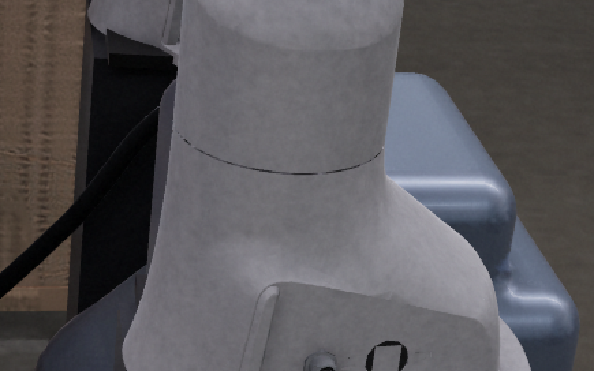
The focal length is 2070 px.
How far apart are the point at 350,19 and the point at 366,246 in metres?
0.123

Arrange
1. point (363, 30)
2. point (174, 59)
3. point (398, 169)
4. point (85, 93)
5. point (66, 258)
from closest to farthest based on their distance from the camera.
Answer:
1. point (363, 30)
2. point (398, 169)
3. point (174, 59)
4. point (85, 93)
5. point (66, 258)

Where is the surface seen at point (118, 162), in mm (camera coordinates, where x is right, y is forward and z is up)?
(-128, 1483, 16)

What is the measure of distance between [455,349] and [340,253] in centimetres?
8.9

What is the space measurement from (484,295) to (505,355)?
0.231ft

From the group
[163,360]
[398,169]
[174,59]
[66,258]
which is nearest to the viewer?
[163,360]

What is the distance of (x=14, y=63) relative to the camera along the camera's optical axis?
2.433 metres

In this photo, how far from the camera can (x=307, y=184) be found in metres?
1.027

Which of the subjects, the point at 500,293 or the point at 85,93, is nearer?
the point at 500,293

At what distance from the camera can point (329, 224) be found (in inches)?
40.95

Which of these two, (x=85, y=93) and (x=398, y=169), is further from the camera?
(x=85, y=93)

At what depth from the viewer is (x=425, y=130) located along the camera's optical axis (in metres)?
1.371

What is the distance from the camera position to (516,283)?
1347 mm

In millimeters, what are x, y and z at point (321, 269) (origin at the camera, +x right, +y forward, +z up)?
(12, 1044, -42)

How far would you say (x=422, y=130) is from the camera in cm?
137.0

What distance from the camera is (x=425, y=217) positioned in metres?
1.099

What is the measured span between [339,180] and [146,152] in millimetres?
527

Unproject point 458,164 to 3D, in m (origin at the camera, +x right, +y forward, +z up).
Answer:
(0.104, 1.327, 0.014)

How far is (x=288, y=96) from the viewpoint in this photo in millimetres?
1004

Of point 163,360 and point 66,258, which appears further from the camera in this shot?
point 66,258

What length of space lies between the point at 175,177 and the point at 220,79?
0.235ft

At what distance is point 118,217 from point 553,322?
38.4cm

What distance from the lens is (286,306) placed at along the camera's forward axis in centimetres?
104.1
